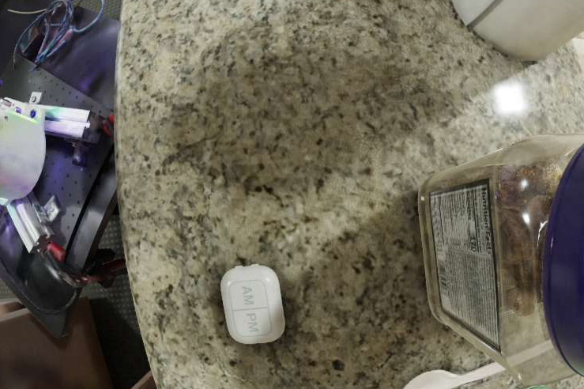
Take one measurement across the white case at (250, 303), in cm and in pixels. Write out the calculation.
Physical size ≈ 4.3 cm
Opposite edges: (224, 308), (281, 299)
Size in pixels = √((281 − 224)² + (308 − 299)²) = 58 px
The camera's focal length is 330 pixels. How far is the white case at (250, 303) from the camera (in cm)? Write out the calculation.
Distance from the camera = focal length × physical size / size in pixels = 330 × 4.3 / 58 = 24.5 cm
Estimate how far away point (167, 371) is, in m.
0.248
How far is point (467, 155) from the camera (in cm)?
25.6
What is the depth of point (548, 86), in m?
0.259
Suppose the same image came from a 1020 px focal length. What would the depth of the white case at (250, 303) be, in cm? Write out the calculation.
Distance from the camera = focal length × physical size / size in pixels = 1020 × 4.3 / 58 = 75.6 cm
